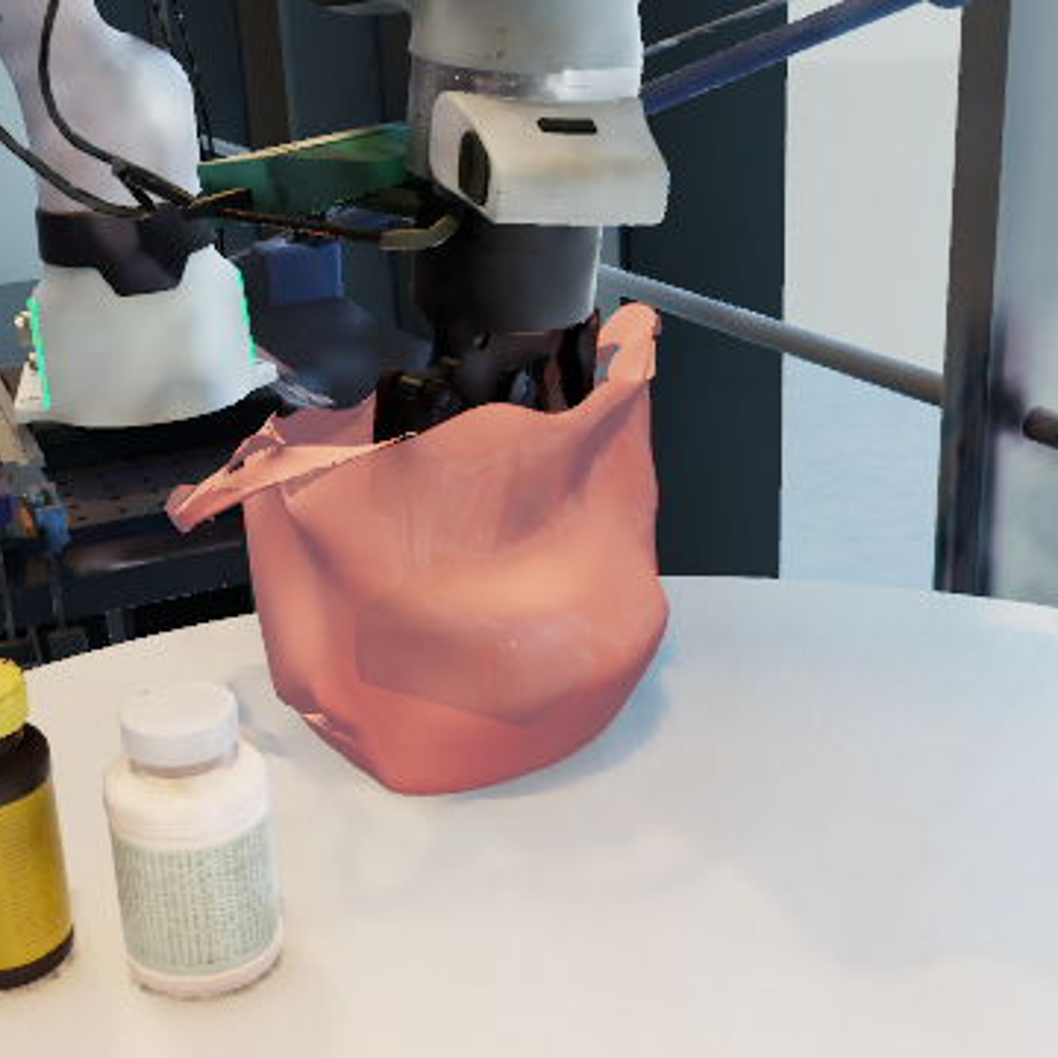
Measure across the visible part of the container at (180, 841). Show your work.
Real size: about 5.3 cm
Opposite edges: (114, 880), (273, 860)
Apparent size = sqrt((273 - 114)^2 + (880 - 860)^2) = 160 px
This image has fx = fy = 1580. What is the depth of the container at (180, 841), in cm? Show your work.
Depth = focal length * real size / apparent size = 1580 * 5.3 / 160 = 52.3 cm
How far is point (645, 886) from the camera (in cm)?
56.9
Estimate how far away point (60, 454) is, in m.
1.068
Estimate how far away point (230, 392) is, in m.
1.075
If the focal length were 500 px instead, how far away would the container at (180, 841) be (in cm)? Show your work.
Depth = focal length * real size / apparent size = 500 * 5.3 / 160 = 16.6 cm
